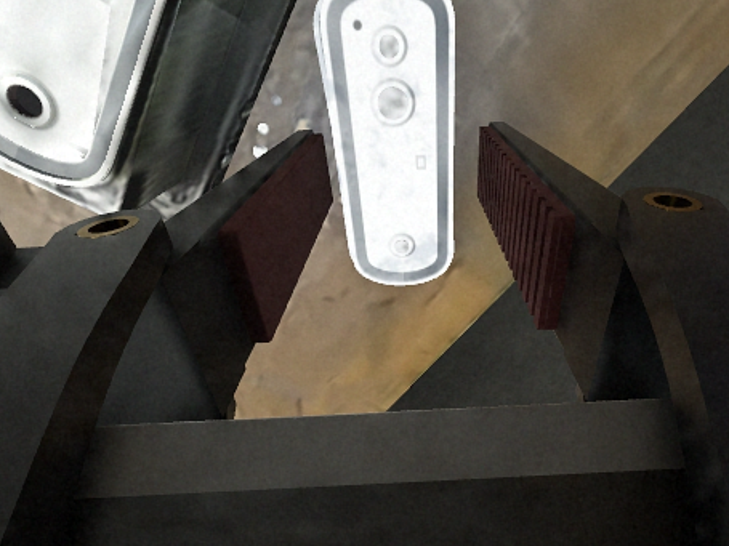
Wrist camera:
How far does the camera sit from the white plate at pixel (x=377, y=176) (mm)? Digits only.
133

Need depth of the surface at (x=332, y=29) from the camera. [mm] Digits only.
113

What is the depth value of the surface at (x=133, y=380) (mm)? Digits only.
56

